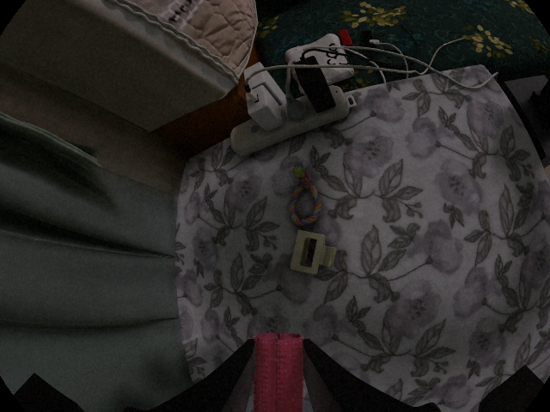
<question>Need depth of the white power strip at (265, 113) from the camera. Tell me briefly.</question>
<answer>It's 28.1cm away.</answer>
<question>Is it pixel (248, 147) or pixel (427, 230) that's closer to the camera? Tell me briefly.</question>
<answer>The closer one is pixel (427, 230).</answer>
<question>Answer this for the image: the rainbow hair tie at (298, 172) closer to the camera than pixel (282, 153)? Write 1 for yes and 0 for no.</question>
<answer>1</answer>
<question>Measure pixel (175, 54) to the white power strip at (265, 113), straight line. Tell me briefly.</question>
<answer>That's roughly 14.6cm.</answer>
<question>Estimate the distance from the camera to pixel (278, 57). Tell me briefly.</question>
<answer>Maybe 47.7cm.</answer>
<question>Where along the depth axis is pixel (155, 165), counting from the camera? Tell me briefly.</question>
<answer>The camera is 40.0cm from pixel (155, 165).</answer>
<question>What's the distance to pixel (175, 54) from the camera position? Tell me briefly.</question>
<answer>Roughly 21.5cm.</answer>
